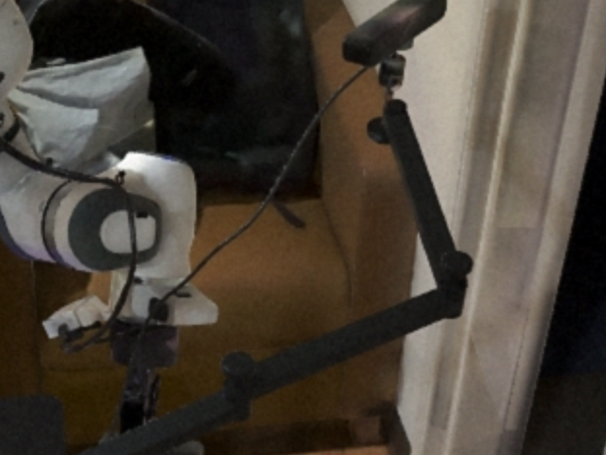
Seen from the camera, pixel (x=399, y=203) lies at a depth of 2.2 m.
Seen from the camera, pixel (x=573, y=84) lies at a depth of 2.0 m.
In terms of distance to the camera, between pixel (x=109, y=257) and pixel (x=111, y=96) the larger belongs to pixel (x=111, y=96).
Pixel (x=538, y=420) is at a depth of 2.7 m.
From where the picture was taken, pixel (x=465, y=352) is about 2.3 m away.
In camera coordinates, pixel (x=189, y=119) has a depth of 2.4 m.
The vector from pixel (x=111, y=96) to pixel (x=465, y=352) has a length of 0.8 m.
